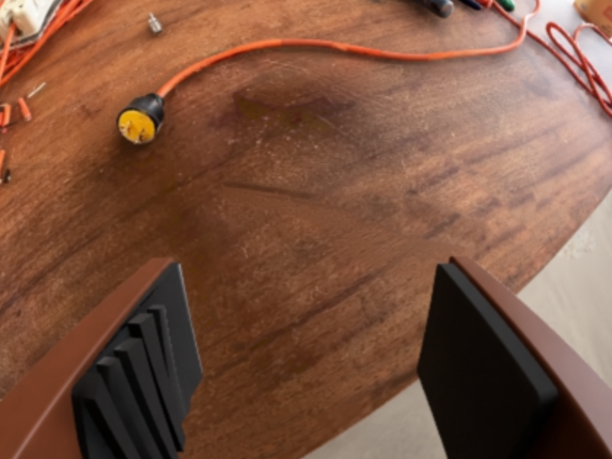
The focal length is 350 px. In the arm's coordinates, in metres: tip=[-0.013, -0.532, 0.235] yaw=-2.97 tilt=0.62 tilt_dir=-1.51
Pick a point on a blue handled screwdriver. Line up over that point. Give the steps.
Blue handled screwdriver: at (440, 8)
Where the gripper would land: (287, 336)
Error right in the picture ~ 0.174 m
Error up in the picture ~ 0.353 m
Picture right, in the arm's axes = (cos(yaw), sin(yaw)) = (cos(-2.97), sin(-2.97)) = (-0.985, -0.171)
Picture up, in the arm's axes = (-sin(yaw), cos(yaw)) = (0.171, -0.985)
Move = error right * picture right + error up * picture up = 0.174 * (-0.985, -0.171) + 0.353 * (0.171, -0.985) = (-0.111, -0.377) m
Target = tip + move = (-0.013, -0.532) + (-0.111, -0.377) = (-0.124, -0.909) m
Distance to move = sqrt((-0.111)**2 + (-0.377)**2) = 0.393 m
Lined up already (within 0.02 m)? 0.393 >= 0.02, so no
